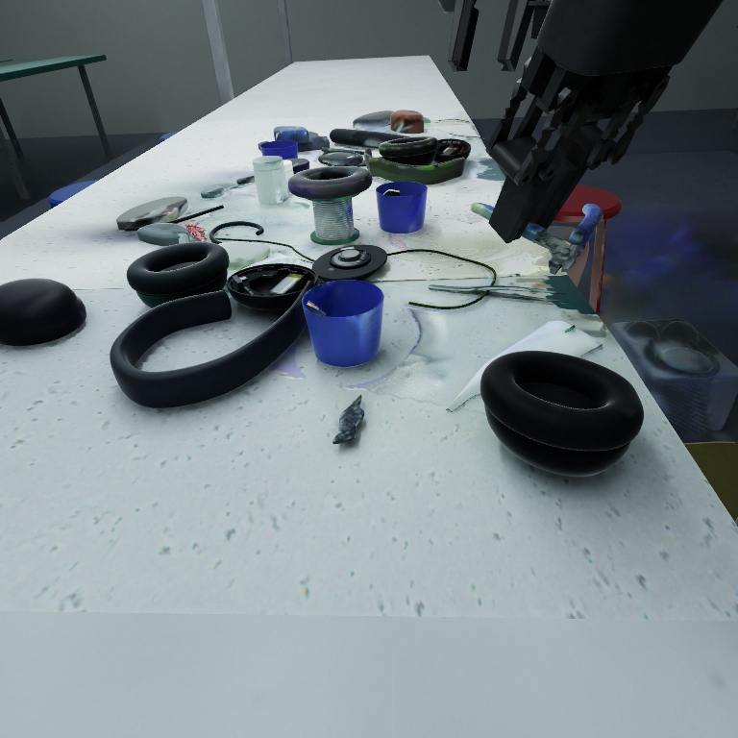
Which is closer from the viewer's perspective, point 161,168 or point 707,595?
point 707,595

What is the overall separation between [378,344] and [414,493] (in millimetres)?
151

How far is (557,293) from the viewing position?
1.611ft

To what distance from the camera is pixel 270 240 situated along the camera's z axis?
2.181 ft

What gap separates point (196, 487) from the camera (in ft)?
1.06

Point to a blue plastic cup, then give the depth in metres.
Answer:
[342,305], 0.453 metres

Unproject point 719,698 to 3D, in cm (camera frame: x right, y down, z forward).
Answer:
(14.5, 13.6, 21.6)

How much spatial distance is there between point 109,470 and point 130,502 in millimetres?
37

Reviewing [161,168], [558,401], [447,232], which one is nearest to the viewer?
[558,401]

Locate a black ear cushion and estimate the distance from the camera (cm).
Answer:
(579, 413), 27.7 cm

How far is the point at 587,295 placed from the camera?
6.745 ft

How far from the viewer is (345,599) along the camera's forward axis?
25.9 cm

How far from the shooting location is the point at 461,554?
0.28 metres

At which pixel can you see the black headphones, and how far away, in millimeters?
[163,389], 374 millimeters

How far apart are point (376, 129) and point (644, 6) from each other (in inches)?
42.20

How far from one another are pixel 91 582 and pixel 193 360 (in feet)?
0.68

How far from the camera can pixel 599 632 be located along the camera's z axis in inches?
9.45

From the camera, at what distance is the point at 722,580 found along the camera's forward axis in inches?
10.16

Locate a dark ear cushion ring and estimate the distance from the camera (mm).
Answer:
(309, 185), 591 mm

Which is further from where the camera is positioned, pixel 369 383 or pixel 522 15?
pixel 522 15

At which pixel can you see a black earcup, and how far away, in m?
[27,307], 0.462 m

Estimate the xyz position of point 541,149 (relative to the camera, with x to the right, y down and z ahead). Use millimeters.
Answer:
(96, -122, 290)
